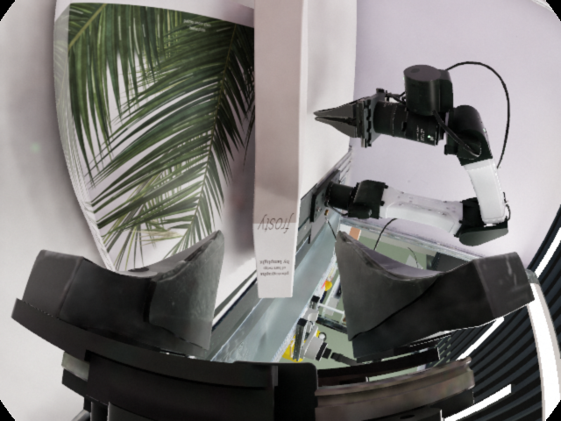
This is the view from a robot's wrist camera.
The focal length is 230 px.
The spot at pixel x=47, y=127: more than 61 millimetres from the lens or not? Yes
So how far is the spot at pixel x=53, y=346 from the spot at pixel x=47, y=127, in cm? 15.0 centimetres
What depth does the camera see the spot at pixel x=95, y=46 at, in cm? 6.3 centimetres
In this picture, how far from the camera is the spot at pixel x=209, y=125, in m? 0.146 metres
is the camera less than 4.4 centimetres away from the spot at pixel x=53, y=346 No
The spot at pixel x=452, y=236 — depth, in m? 0.749 metres
